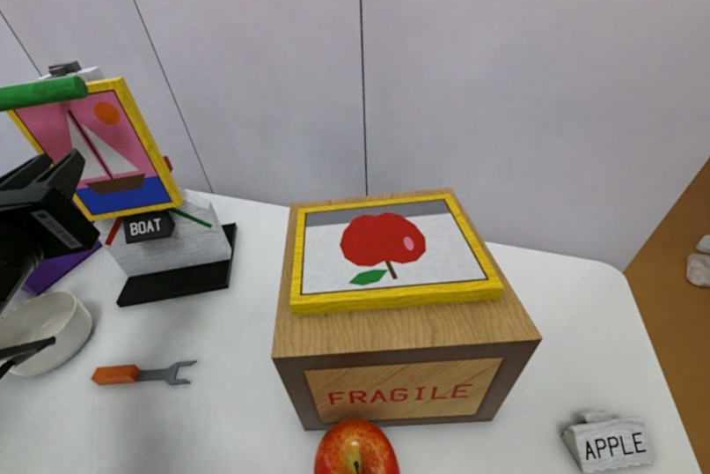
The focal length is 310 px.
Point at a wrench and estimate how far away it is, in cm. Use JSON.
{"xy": [157, 374], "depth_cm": 40.5}
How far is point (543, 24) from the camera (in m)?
0.331
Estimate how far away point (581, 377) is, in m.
0.347
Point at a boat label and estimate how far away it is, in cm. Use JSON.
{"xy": [136, 231], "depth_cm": 45.7}
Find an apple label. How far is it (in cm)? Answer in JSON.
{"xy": [588, 445], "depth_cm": 28.4}
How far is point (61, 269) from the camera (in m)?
0.575
